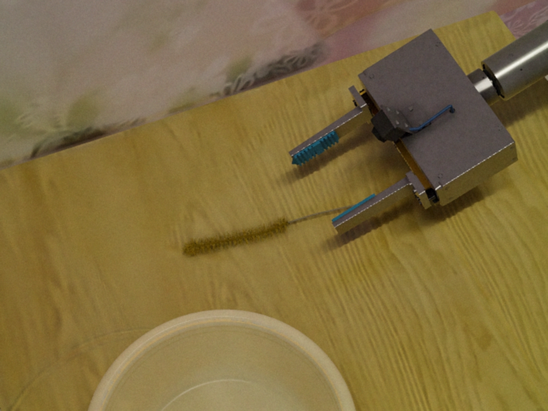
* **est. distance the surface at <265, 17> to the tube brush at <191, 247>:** 24.0 centimeters
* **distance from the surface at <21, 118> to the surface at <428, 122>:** 39.9 centimeters
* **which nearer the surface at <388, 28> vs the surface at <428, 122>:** The surface at <428, 122>
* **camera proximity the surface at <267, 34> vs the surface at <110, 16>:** The surface at <110, 16>
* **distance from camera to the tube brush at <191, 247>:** 103.4 centimeters
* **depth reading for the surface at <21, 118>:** 104.6 centimeters
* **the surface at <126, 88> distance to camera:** 106.3 centimeters
